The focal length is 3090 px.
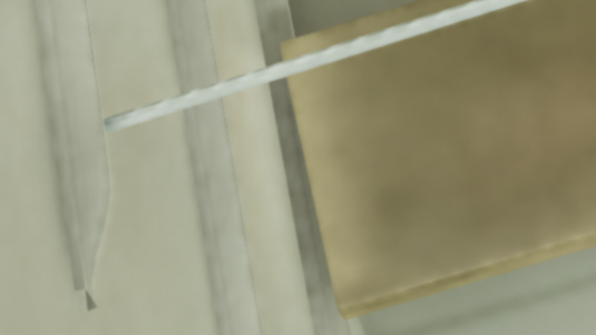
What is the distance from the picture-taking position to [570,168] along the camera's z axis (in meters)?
0.60

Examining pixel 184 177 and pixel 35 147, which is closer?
pixel 35 147

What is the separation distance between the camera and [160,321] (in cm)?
47.4

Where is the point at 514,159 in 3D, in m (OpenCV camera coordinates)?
(0.042, -0.002, 0.604)

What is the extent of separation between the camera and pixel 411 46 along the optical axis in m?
0.63

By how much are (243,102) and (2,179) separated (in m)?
0.21

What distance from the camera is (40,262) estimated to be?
0.41 metres

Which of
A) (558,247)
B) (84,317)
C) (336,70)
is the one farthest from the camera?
(336,70)

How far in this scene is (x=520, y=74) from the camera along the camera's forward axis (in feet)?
2.02

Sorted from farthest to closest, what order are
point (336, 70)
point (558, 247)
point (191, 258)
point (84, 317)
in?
point (336, 70), point (558, 247), point (191, 258), point (84, 317)

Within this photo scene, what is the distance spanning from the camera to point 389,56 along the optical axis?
627 mm

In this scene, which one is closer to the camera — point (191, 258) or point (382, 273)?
point (191, 258)

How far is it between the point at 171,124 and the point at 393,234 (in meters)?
0.08

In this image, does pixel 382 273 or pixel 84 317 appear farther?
pixel 382 273

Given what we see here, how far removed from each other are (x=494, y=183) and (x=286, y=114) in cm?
6.5

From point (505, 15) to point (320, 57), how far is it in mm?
185

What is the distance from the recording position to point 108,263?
450 millimetres

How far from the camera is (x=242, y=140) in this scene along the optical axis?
600 mm

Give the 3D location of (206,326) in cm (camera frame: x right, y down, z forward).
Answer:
(-1.5, 2.6, 50.8)

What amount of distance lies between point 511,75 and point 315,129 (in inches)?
1.61

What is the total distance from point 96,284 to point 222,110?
112mm

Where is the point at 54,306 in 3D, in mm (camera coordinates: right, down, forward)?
(-32, 18, 409)

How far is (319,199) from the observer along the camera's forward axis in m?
0.61
